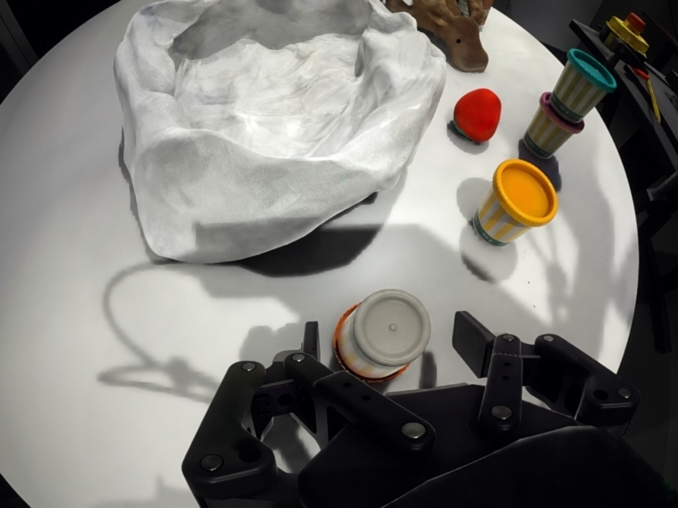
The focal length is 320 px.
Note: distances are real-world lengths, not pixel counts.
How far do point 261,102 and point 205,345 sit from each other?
211 millimetres

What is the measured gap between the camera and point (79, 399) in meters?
0.162

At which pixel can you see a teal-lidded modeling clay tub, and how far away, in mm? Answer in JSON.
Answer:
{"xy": [571, 83], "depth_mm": 189}

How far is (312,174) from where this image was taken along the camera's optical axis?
15.4cm

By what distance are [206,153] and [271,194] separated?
0.043 metres

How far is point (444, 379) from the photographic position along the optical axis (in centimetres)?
18.7

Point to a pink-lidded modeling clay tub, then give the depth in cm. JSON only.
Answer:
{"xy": [552, 135], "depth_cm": 23.8}

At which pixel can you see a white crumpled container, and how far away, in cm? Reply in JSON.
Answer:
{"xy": [215, 124], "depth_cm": 24.8}

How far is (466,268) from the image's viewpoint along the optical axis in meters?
0.218

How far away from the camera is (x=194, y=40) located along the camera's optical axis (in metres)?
0.269

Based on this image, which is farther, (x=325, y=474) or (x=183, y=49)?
(x=183, y=49)

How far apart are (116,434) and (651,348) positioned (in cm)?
174.4

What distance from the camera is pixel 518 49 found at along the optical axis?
36.7cm

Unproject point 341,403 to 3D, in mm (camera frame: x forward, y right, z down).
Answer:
(84, 1, 42)

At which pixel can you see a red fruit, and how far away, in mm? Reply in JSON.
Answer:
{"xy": [474, 106], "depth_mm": 235}

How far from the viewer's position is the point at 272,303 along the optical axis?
202mm

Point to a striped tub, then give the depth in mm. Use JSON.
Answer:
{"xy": [396, 315], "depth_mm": 148}

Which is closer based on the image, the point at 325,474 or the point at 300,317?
the point at 325,474

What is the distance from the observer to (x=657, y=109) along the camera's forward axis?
0.846 ft

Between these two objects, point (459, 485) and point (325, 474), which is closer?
point (459, 485)

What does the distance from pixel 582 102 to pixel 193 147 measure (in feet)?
0.970

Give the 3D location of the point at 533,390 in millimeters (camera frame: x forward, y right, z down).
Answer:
(114, 86, 60)
